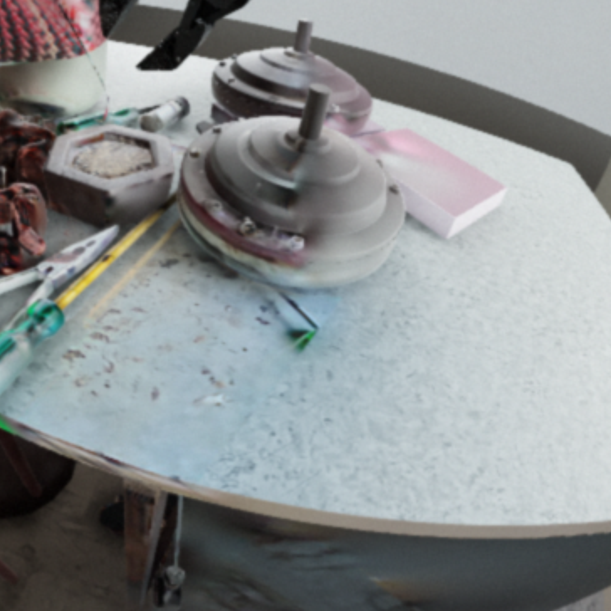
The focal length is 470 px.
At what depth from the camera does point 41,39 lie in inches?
12.83

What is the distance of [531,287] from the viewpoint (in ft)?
1.429

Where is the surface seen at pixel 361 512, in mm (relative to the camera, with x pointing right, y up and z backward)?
(35, -113, -242)

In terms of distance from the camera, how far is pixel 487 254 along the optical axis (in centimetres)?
45.9

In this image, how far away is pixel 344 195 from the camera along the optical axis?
1.115 feet

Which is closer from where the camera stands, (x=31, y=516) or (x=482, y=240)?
(x=482, y=240)

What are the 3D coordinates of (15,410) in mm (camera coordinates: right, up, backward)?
(-153, -65, -220)

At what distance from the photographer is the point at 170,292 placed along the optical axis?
12.48 inches

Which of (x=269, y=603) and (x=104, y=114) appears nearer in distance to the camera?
(x=104, y=114)

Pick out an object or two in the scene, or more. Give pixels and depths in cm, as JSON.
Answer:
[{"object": "green screwdriver", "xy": [5, 356], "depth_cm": 21.6}, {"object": "large metal disc", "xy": [244, 170], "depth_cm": 33.2}, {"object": "hexagonal block", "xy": [133, 183], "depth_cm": 32.4}]

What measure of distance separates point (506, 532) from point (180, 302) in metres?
0.267

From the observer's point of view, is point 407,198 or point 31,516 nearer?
point 407,198

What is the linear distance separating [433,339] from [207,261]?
18.3 centimetres

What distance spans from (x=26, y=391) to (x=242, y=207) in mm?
191

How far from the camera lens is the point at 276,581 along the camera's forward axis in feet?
1.407

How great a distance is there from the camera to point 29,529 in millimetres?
823

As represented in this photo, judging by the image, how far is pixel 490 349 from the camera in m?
0.359

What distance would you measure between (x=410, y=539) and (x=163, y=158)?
35.0 cm
